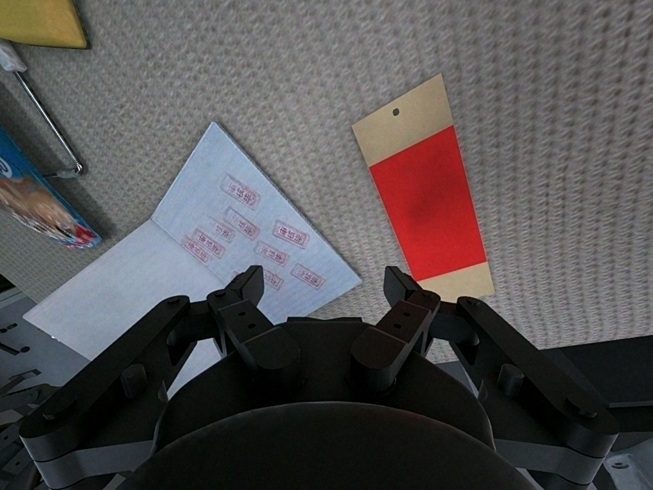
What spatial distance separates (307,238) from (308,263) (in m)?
0.031

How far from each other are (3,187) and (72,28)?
187 millimetres

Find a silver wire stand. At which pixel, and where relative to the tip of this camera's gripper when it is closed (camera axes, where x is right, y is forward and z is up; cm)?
(12, 65), offset (-27.6, 3.2, 18.1)

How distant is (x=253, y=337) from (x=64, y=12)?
0.287m

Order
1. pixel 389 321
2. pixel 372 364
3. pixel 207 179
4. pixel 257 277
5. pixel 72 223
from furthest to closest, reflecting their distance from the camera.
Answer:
1. pixel 72 223
2. pixel 207 179
3. pixel 257 277
4. pixel 389 321
5. pixel 372 364

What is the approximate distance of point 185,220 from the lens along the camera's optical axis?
0.236m

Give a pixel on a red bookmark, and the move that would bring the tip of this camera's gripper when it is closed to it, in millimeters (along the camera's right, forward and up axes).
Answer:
(411, 194), offset (78, 34, 66)

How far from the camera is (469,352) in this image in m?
0.094

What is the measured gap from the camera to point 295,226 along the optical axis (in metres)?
0.216

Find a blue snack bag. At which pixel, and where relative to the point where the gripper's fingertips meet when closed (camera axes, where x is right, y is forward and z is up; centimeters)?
(65, 228), offset (-29.9, 8.8, 4.1)

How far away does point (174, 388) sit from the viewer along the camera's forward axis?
0.250 metres

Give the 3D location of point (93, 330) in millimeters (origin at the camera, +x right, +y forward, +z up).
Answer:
(-251, 226, -92)

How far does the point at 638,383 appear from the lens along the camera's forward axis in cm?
26.7

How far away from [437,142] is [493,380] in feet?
0.537

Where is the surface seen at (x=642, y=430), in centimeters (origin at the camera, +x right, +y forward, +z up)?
(36.3, 24.2, -21.3)

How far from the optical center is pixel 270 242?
9.07 inches

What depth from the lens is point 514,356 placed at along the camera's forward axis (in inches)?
2.61

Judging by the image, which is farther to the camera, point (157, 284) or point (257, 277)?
point (157, 284)

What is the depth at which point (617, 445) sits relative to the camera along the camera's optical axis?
0.258 meters

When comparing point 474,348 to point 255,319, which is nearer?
point 255,319
